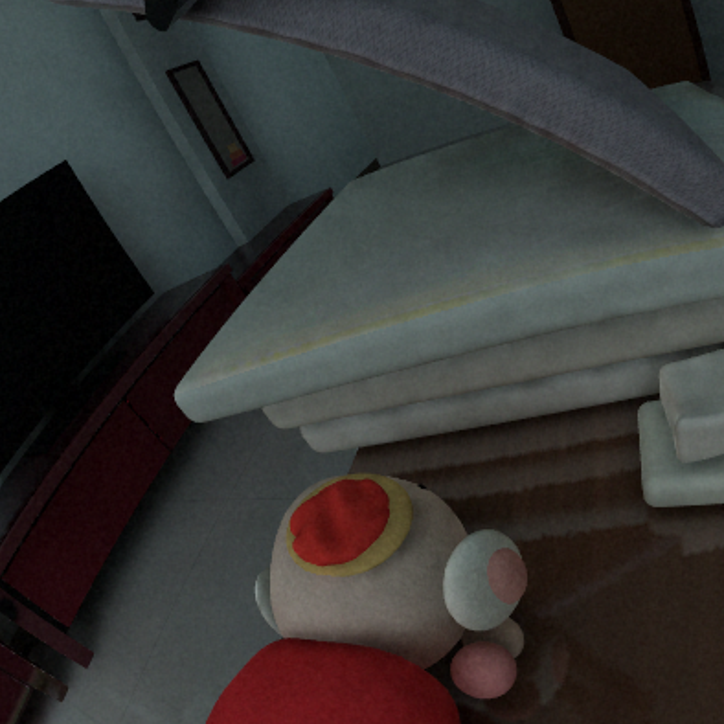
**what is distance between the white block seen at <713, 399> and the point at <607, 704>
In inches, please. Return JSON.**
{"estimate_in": 9.6}

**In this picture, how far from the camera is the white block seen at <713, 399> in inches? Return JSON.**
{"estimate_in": 12.8}

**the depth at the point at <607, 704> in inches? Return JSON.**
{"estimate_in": 10.7}

